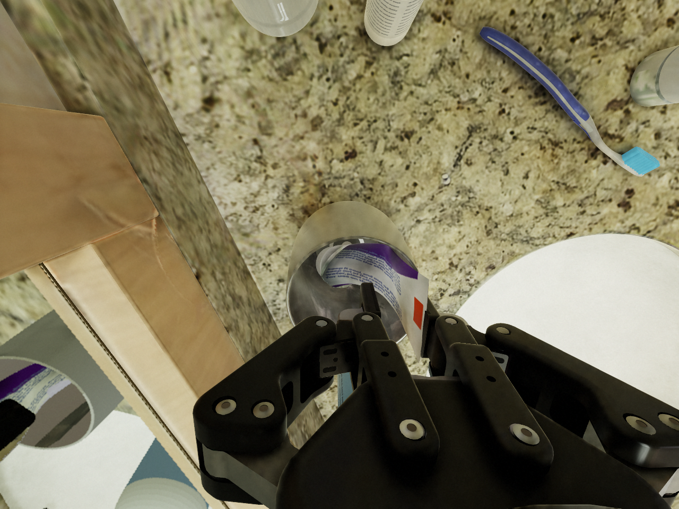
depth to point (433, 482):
6.2 centimetres
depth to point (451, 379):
9.4 centimetres
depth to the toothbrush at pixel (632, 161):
24.1 centimetres
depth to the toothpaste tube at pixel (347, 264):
21.3 centimetres
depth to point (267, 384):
8.3 centimetres
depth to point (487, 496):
6.0 centimetres
